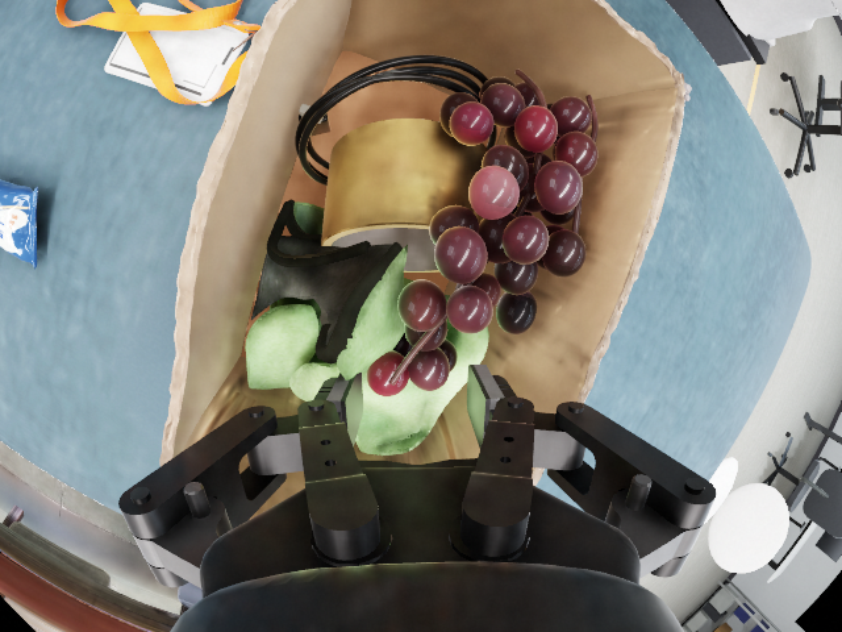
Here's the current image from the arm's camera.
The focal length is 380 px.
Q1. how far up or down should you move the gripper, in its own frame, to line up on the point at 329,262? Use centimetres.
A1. up: 5 cm

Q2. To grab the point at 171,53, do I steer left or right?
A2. left

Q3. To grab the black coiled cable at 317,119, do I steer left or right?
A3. left

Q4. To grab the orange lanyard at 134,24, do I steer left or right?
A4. left

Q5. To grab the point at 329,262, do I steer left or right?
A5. left

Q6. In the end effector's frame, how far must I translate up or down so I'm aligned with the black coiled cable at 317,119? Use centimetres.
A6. up: 11 cm

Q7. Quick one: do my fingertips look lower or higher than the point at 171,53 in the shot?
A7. lower

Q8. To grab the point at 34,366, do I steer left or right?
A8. left

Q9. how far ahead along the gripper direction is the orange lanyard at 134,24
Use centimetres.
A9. 5 cm

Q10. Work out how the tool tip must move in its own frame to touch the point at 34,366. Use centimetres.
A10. left: 32 cm / down: 2 cm / forward: 5 cm

